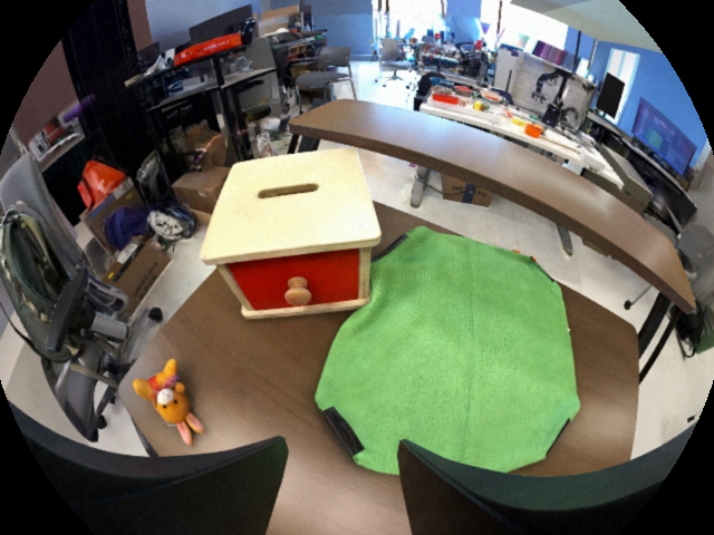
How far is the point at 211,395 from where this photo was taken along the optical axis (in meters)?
0.212

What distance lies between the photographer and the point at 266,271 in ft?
0.706

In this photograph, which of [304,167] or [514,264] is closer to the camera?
[304,167]

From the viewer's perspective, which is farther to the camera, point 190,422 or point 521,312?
point 521,312

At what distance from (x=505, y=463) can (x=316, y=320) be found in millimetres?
248

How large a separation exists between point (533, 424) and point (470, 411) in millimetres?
79

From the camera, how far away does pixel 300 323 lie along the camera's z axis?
0.873 ft

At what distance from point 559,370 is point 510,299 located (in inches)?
4.35

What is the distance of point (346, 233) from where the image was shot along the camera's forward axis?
7.66 inches

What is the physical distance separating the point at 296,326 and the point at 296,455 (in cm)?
13.3

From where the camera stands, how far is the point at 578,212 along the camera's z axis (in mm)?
196

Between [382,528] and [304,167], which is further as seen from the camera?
[304,167]

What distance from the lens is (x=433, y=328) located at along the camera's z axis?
10.27 inches

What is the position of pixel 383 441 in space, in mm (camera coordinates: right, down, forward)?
(23, 155, 191)

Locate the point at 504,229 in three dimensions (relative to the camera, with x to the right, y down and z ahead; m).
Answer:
(0.906, -0.236, 1.391)

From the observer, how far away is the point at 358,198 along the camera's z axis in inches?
8.65

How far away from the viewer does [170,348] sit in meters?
0.239
